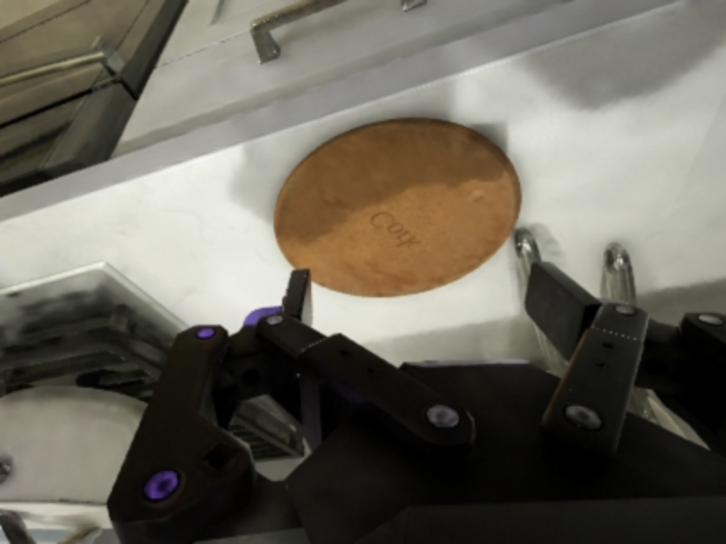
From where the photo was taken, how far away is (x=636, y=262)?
0.382m

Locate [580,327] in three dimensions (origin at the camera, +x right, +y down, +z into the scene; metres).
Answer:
(0.067, 0.017, 0.130)

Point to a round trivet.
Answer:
(385,238)

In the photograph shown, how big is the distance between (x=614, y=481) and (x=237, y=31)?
0.491 meters

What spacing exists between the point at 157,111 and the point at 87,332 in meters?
0.216

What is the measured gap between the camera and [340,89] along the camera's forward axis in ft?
0.832

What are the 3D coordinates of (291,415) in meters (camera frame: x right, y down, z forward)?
(-0.020, 0.040, 0.111)

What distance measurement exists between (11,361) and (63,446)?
0.315 ft

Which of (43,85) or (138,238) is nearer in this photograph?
(138,238)

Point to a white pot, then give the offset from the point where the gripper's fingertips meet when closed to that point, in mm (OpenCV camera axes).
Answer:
[12,459], offset (-336, 168, 164)

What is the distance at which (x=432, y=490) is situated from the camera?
0.229 ft

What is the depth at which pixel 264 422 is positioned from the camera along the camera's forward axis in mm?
587

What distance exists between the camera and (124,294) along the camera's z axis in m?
0.361

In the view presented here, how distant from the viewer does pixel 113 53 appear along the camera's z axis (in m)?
0.421

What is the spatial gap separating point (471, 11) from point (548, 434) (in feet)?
1.052

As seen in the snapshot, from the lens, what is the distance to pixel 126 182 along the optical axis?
0.265 m

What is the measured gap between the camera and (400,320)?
439 mm

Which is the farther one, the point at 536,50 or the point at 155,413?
the point at 536,50

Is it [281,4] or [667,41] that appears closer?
[667,41]
